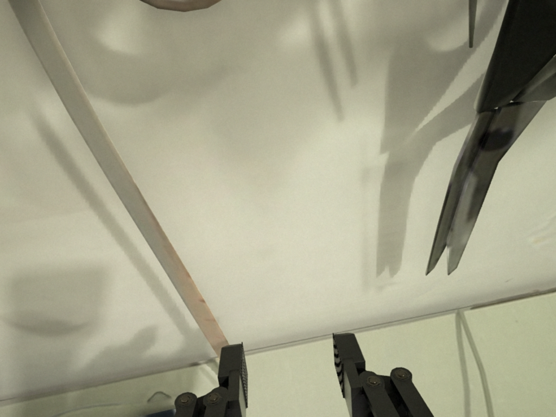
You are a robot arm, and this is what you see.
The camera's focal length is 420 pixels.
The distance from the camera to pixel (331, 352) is 37.8 cm.
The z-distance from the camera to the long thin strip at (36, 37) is 10.5 cm.
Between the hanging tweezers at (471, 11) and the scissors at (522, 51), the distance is 3.4 cm.
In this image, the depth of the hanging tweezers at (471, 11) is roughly 11.8 cm.
